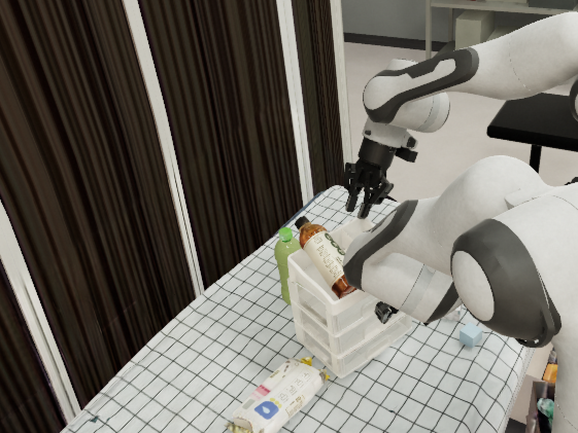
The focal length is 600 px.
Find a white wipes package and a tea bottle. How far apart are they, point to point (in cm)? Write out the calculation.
White wipes package: pixel (257, 415), depth ≈ 116.2 cm
Tea bottle: pixel (334, 254), depth ≈ 119.8 cm
Gap across the image ≈ 34.1 cm
Depth gap = 119.8 - 116.2 = 3.6 cm
Distance = sqrt(gap across the image^2 + depth gap^2) = sqrt(34.1^2 + 3.6^2) = 34.3 cm
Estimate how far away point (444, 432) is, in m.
1.15
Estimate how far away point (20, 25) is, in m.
1.19
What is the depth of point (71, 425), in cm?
125.4
